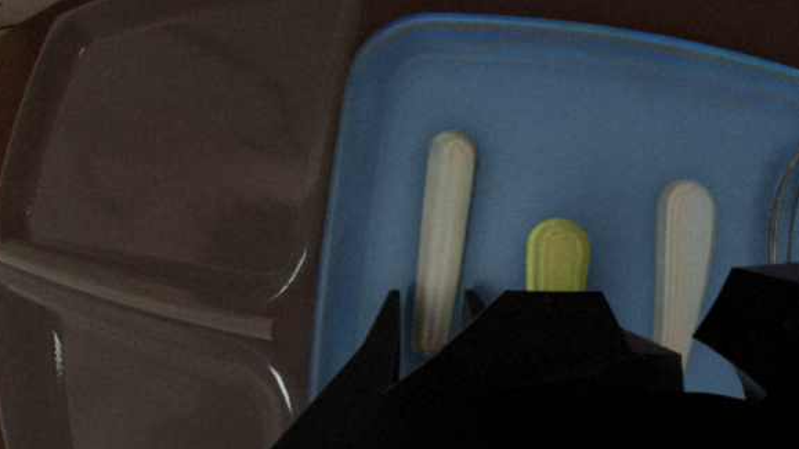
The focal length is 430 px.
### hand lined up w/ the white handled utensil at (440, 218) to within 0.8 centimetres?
No

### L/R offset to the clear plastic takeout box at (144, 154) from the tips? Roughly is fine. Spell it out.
Left by thirteen centimetres

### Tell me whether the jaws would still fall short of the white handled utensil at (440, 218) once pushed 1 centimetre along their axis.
Yes

